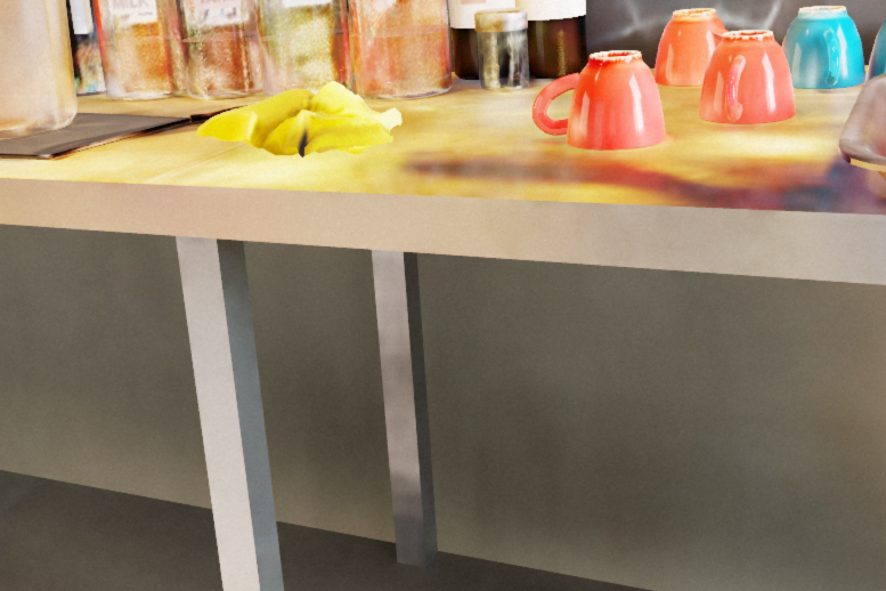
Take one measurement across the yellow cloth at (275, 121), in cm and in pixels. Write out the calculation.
True size ≈ 14.4 cm
Edges: (200, 126), (401, 114)
Size in pixels = sqrt((401 - 200)^2 + (126 - 114)^2) = 201 px
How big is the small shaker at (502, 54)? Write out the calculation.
True size ≈ 5.0 cm
Edges: (501, 32), (505, 90)
Size in pixels = sqrt((505 - 501)^2 + (90 - 32)^2) = 58 px
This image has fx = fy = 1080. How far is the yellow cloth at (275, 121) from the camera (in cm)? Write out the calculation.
Distance from the camera = focal length * true size / size in pixels = 1080 * 14.4 / 201 = 77.4 cm
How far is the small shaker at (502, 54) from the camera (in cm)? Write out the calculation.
Distance from the camera = focal length * true size / size in pixels = 1080 * 5.0 / 58 = 93.1 cm
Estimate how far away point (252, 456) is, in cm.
83.1
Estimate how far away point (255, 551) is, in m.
0.842
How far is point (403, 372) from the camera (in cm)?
112.6
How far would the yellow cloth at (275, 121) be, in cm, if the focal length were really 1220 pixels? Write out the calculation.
Distance from the camera = focal length * true size / size in pixels = 1220 * 14.4 / 201 = 87.4 cm
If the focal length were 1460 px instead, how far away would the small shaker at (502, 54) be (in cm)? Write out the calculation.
Distance from the camera = focal length * true size / size in pixels = 1460 * 5.0 / 58 = 125.9 cm
